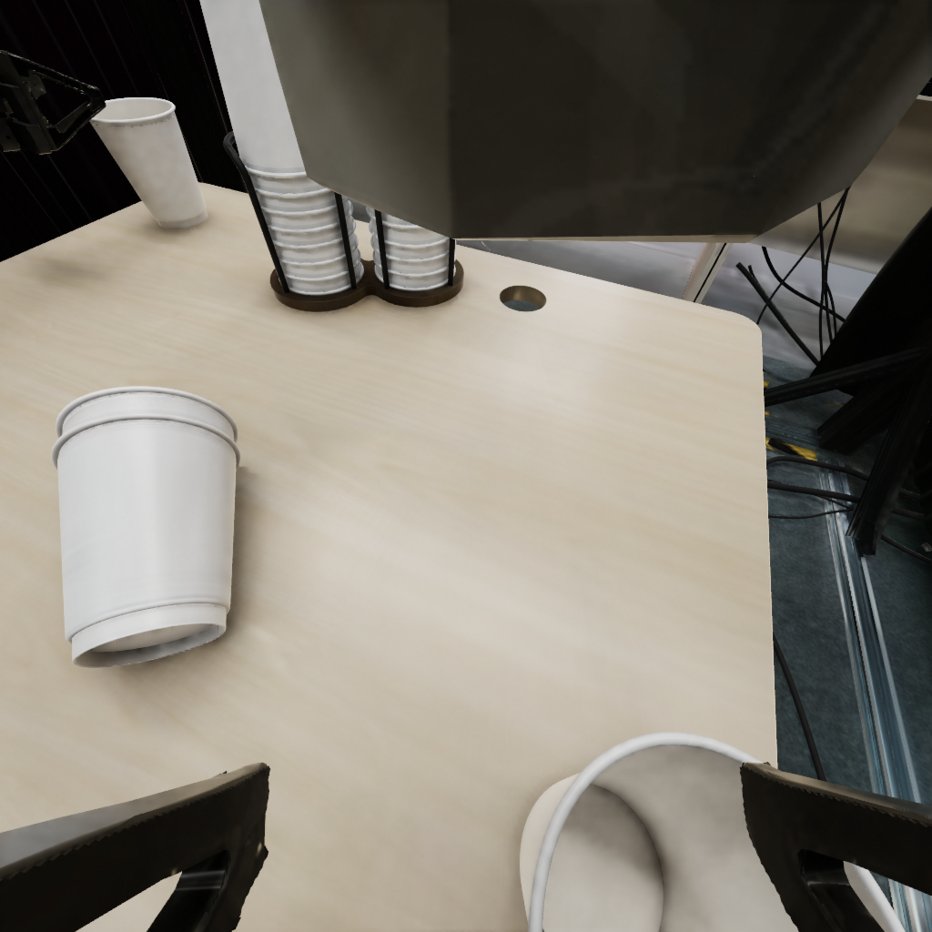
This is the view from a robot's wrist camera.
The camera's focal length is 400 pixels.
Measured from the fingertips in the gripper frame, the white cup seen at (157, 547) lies 15.3 cm left, 4.0 cm up and 10.7 cm forward.
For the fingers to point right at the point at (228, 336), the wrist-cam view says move up.
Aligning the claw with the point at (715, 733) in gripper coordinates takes 12.2 cm right and 5.7 cm down.
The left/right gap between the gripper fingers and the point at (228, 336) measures 23.6 cm left.
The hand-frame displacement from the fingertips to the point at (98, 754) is 18.5 cm left, 5.9 cm down and 12.5 cm forward.
